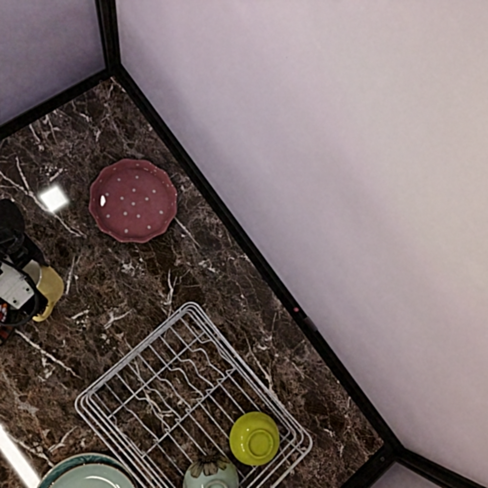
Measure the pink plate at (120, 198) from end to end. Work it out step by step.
True size ≈ 19.2 cm
Edges: (90, 199), (176, 202)
Apparent size = sqrt((176 - 90)^2 + (202 - 199)^2) = 86 px
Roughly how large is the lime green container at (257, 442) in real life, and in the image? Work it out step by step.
True size ≈ 10.8 cm
Edges: (229, 438), (279, 438)
Apparent size = 279 - 229 = 50 px
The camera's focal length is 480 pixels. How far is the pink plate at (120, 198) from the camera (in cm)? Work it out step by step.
Distance from the camera = focal length * true size / apparent size = 480 * 19.2 / 86 = 107.2 cm
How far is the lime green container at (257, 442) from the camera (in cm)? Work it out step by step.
Distance from the camera = focal length * true size / apparent size = 480 * 10.8 / 50 = 103.7 cm
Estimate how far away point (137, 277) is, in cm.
109.5
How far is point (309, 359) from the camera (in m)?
1.148
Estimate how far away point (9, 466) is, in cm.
98.4
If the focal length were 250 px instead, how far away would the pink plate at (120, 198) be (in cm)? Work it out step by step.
Distance from the camera = focal length * true size / apparent size = 250 * 19.2 / 86 = 55.8 cm
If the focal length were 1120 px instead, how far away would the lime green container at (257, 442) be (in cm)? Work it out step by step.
Distance from the camera = focal length * true size / apparent size = 1120 * 10.8 / 50 = 241.9 cm
